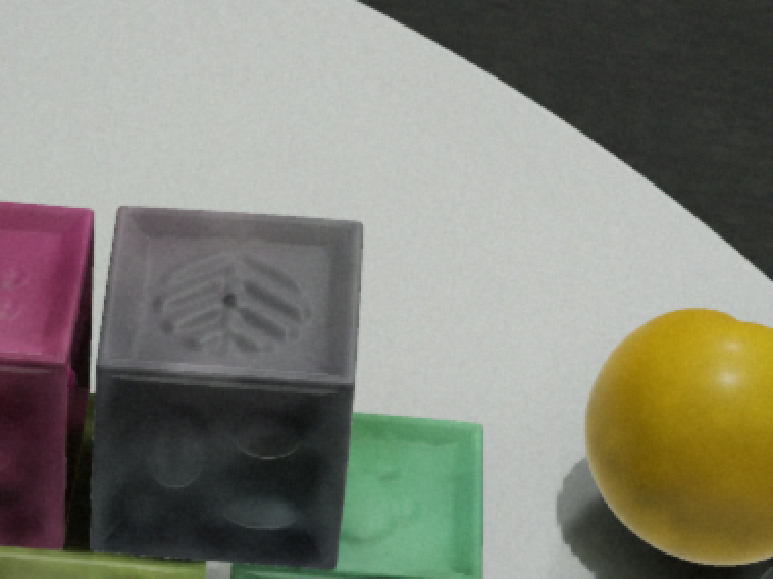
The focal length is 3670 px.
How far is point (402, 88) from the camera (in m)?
1.02
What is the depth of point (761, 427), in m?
0.83
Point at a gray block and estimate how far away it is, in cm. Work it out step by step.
Location: (209, 394)
Opposite edges: (212, 560), (237, 212)
Apparent span = sqrt((237 - 212)**2 + (560 - 212)**2) = 349 px
Physical span ~ 7.5 cm
Depth = focal length * physical span / apparent span = 3670 * 7.5 / 349 = 78.9 cm
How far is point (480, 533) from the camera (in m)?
0.80
